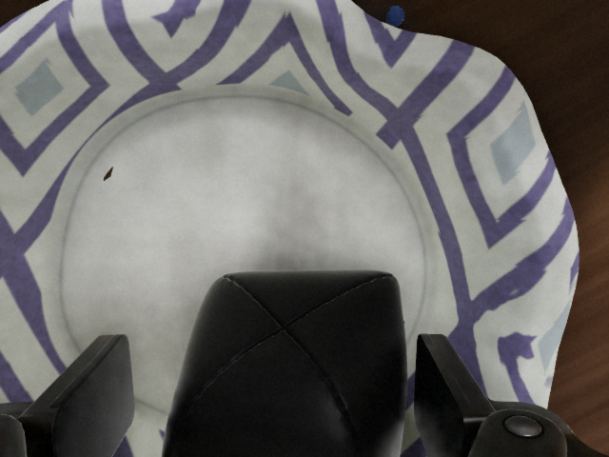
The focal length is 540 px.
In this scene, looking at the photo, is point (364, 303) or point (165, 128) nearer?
point (364, 303)

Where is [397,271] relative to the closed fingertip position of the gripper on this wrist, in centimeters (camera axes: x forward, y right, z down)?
(1.4, 3.2, -2.1)

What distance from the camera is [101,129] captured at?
13.8 centimetres

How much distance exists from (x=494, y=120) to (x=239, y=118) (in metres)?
0.06

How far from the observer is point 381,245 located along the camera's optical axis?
145 millimetres

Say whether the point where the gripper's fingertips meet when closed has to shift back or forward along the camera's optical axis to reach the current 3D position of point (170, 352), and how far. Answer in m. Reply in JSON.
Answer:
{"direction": "forward", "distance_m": 0.019}

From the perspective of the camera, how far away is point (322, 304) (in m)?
0.12

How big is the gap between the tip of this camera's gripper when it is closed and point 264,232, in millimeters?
34

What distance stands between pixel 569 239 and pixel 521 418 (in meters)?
0.04

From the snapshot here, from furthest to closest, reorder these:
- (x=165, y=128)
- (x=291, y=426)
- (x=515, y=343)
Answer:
(x=165, y=128)
(x=515, y=343)
(x=291, y=426)

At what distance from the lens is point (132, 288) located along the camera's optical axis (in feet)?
0.48

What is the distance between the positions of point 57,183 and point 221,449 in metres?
0.08

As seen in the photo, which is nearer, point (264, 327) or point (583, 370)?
point (264, 327)

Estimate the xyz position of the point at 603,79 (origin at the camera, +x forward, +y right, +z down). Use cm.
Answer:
(13.9, 7.7, -3.8)

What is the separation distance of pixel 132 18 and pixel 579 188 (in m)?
0.12

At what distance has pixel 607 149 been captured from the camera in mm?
142

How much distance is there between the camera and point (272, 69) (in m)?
0.13

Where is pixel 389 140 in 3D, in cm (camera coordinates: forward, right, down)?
(13.5, 2.1, -2.2)

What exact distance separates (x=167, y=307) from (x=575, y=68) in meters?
0.12

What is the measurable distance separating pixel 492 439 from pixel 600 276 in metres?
0.09

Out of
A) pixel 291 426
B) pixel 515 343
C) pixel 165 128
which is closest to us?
pixel 291 426

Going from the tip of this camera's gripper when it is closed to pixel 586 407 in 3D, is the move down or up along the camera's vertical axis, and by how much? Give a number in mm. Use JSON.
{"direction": "down", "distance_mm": 19}

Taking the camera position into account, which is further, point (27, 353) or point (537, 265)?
point (27, 353)

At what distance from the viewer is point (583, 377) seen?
15.4 centimetres

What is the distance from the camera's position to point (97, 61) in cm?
11.3

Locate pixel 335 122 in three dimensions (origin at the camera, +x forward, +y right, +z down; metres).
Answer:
(0.139, 0.008, -0.027)

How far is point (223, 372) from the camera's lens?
0.11m
